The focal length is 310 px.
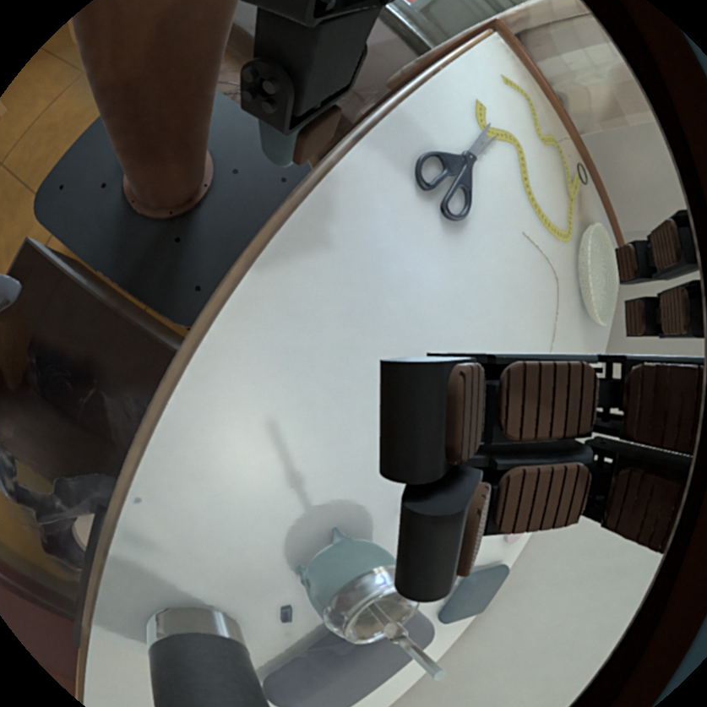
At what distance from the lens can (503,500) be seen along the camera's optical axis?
0.194 feet

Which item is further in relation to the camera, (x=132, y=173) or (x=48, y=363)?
(x=48, y=363)

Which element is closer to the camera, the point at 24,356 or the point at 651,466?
the point at 651,466

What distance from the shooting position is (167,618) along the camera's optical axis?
15.8 cm

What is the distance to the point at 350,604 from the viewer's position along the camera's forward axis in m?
0.162

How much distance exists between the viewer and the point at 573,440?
0.071 m

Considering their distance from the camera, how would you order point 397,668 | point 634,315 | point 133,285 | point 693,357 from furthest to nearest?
point 133,285 → point 397,668 → point 634,315 → point 693,357

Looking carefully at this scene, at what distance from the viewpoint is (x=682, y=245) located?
6.1 cm

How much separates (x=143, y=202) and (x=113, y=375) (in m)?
0.447

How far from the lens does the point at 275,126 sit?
64 mm

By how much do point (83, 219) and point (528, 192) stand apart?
0.766m

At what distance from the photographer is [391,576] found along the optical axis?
17.8 cm

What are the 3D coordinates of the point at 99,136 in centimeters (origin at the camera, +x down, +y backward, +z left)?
(-45.5, -38.4, 54.4)

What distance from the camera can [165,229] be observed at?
0.502m

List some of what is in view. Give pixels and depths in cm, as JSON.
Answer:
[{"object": "dark grey thermos", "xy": [203, 665], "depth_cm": 12.4}, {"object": "flat grey-green case", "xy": [476, 600], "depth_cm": 33.9}, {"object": "thin whitish rod", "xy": [394, 634], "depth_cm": 11.7}, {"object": "yellow tape measure", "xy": [503, 137], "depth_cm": 28.7}, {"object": "scissors", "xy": [464, 171], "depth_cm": 25.4}]

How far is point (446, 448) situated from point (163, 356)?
0.827 m

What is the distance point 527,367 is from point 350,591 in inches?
7.72

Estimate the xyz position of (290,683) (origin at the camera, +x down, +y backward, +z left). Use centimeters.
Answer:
(35.0, -19.1, 7.5)
